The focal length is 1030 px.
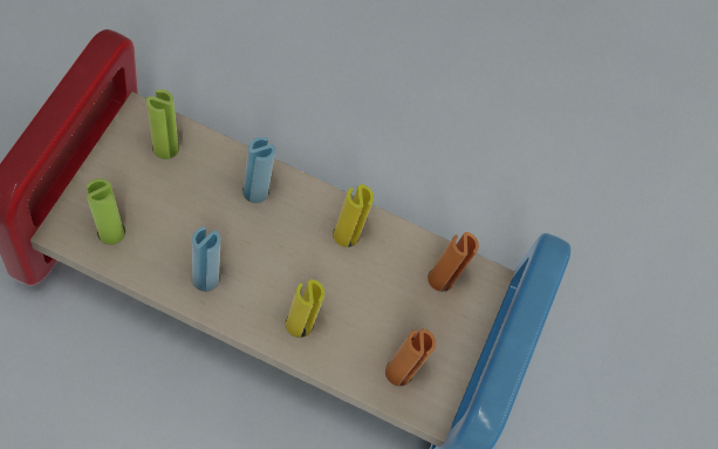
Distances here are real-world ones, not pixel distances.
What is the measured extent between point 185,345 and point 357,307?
9.4cm

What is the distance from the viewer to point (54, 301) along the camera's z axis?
501 mm

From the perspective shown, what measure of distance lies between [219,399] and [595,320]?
0.199m

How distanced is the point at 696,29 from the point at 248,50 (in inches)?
10.86

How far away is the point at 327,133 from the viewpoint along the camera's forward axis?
56.5 centimetres

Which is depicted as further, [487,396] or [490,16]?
[490,16]

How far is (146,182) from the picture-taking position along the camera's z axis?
477 mm

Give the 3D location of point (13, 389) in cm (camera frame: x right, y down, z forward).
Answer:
(-16.2, 7.8, 47.9)

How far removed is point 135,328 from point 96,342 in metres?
0.020

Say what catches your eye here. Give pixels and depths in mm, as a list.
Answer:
- peg bench (282,246): 474 mm

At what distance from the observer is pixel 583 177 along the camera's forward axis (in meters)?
0.577

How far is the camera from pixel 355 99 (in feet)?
1.893

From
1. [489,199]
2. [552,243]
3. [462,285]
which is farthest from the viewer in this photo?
[489,199]

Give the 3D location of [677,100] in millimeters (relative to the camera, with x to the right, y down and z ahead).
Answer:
(188, -73, 610)

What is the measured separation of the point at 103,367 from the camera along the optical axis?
490 millimetres

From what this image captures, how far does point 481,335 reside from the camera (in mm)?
469

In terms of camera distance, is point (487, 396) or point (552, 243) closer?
point (487, 396)

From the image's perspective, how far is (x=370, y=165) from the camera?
1.837 feet
